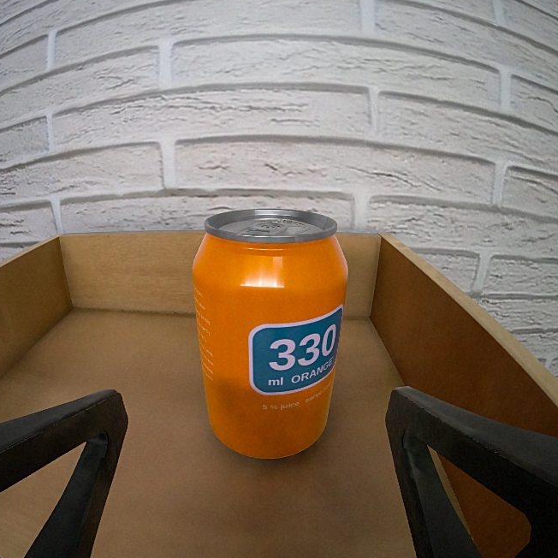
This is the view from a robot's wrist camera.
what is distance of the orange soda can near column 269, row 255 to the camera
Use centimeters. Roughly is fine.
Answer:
11 centimeters.
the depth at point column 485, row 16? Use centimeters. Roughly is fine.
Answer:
19 centimeters.
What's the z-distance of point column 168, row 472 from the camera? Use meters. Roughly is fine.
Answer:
0.13 meters.
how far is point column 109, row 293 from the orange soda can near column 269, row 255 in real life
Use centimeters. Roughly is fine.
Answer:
24 centimeters.
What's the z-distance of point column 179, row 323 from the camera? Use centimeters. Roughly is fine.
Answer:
27 centimeters.
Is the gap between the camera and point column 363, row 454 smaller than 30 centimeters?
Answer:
Yes.
